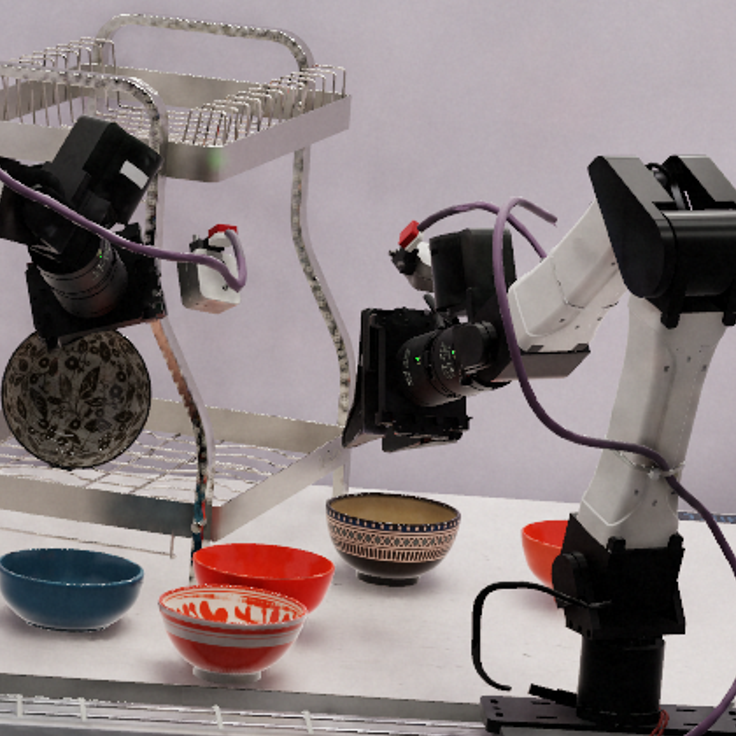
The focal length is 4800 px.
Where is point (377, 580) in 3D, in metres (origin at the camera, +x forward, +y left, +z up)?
(4.006, -0.008, -0.178)

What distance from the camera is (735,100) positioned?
435.7cm

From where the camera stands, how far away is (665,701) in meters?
3.722

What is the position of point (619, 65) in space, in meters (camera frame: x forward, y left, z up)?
(4.341, -0.227, 0.273)

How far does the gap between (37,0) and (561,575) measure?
975 millimetres

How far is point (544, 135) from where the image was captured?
434.8 cm

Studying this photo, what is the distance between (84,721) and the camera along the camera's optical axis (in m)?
3.534

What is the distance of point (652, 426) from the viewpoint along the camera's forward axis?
3.502 metres

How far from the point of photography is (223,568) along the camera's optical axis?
3.859 meters

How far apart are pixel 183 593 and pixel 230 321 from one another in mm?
676

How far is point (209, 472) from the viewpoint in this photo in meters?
3.875

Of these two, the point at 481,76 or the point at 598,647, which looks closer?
the point at 598,647

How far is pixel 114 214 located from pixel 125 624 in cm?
37.1

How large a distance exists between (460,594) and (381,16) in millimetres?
598

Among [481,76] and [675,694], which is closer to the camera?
[675,694]

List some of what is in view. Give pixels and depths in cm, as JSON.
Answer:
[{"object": "blue bowl", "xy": [93, 605], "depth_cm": 375.5}, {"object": "red white patterned bowl", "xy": [256, 633], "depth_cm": 363.0}, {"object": "silver dish rack", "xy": [321, 118], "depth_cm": 409.8}]

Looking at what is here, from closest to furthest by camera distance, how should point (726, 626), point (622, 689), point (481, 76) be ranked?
point (622, 689), point (726, 626), point (481, 76)

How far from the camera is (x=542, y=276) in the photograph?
362.1cm
